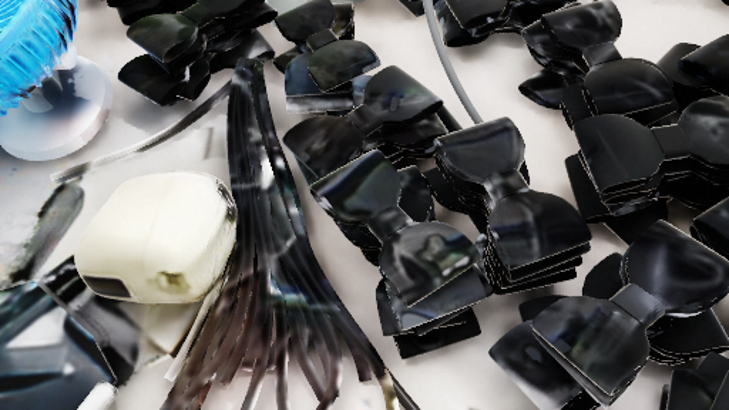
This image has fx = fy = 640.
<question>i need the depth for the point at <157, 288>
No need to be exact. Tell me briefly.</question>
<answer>Around 24 centimeters.</answer>
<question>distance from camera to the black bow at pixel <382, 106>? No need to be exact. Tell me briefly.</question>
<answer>Depth: 28 centimeters.</answer>
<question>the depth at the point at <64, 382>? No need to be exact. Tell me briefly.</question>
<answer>About 24 centimeters from the camera.</answer>
